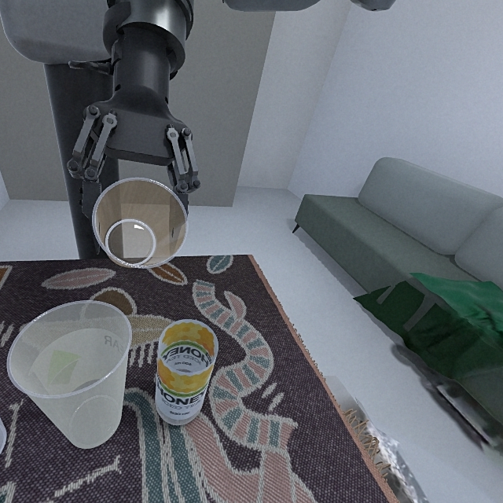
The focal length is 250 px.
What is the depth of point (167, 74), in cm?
22.7
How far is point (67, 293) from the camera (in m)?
0.419
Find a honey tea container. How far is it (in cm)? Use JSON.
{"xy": [184, 400], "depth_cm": 25.2}
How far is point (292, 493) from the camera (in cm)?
26.1
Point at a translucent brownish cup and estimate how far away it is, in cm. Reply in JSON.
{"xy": [129, 222], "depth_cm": 27.8}
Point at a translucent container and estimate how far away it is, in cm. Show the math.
Location: (56, 372)
Edge pixels: (37, 317), (122, 403)
Span in the image = sqrt((122 - 37)^2 + (403 - 317)^2) = 121 px
True span: about 11.2 cm
Depth = focal length * true span / span in the image = 250 * 11.2 / 121 = 23.1 cm
